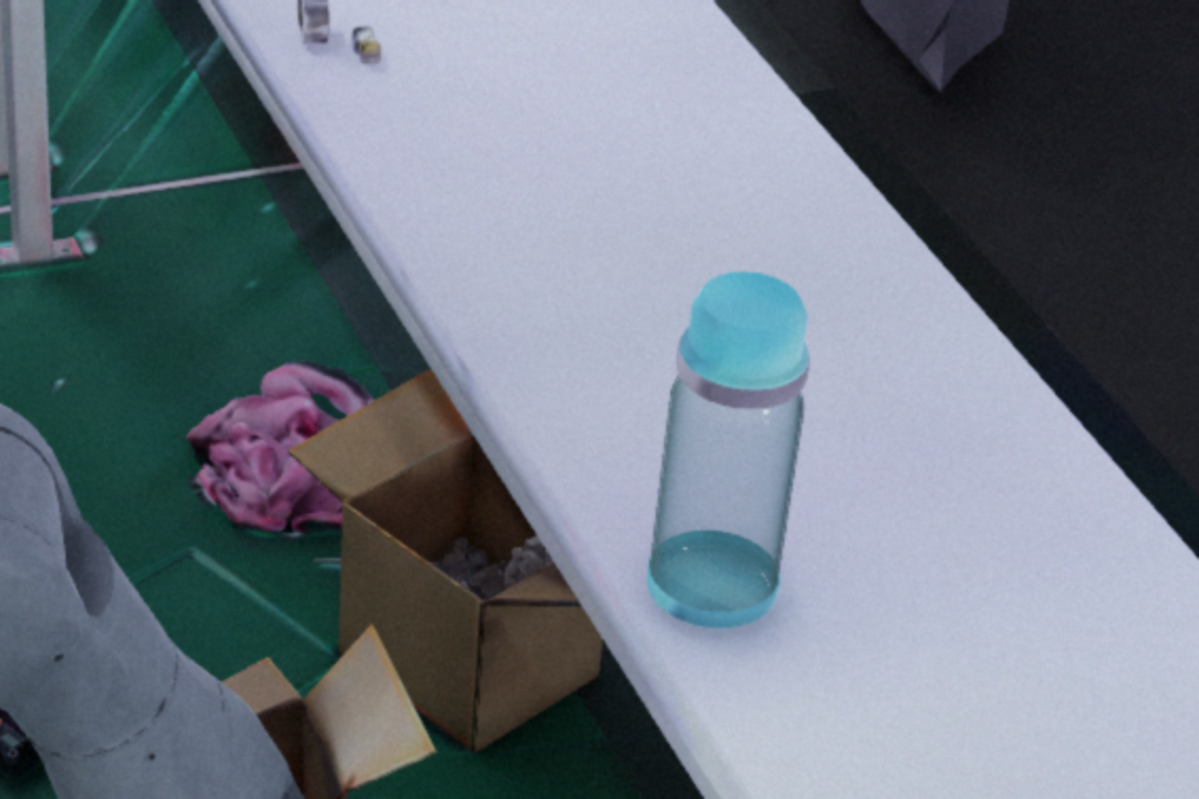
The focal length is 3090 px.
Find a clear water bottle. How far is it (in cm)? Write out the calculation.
Position in the image: (715, 463)
Opposite edges: (707, 627), (754, 272)
Size in pixels = √((754 − 707)² + (627 − 272)²) = 358 px
True size ≈ 19.1 cm
Depth = focal length × true size / size in pixels = 3090 × 19.1 / 358 = 164.9 cm
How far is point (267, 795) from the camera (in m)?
1.549
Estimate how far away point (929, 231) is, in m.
2.820
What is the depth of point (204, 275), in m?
2.661
